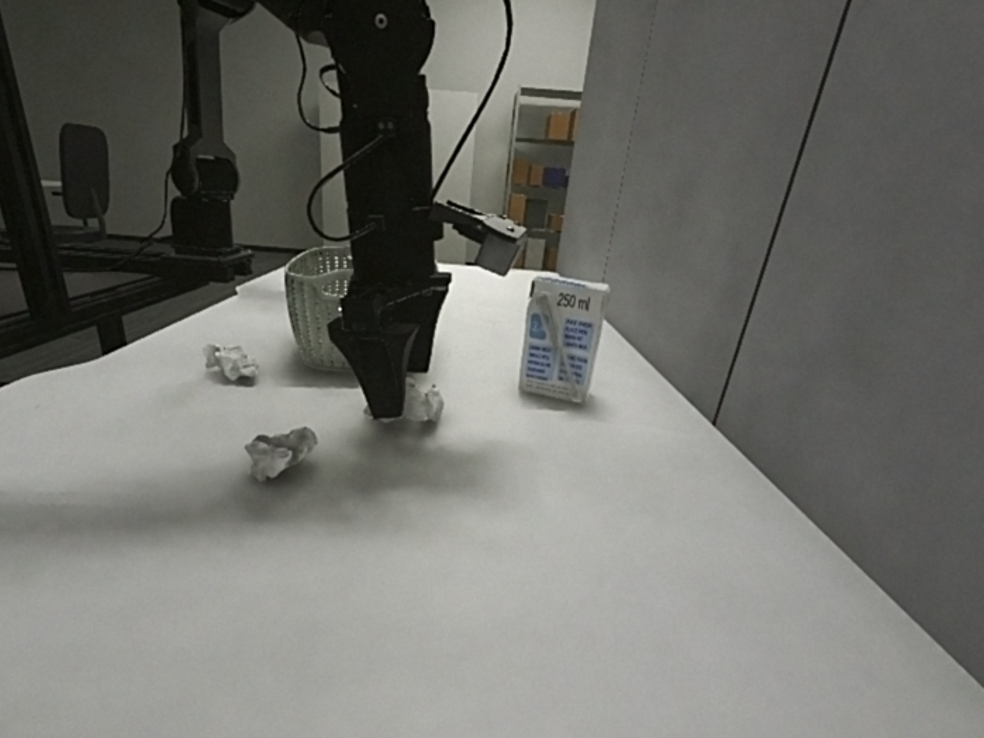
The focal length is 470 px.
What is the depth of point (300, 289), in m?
0.421
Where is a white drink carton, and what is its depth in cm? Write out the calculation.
Position in the image: (569, 368)
Edges: (549, 395), (573, 279)
Size in pixels = √((573 - 549)² + (395 - 279)²) = 118 px
Actual size ≈ 10.9 cm
Depth = focal length · actual size / size in pixels = 470 · 10.9 / 118 = 43.4 cm
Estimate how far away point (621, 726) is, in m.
0.172
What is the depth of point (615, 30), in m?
0.803
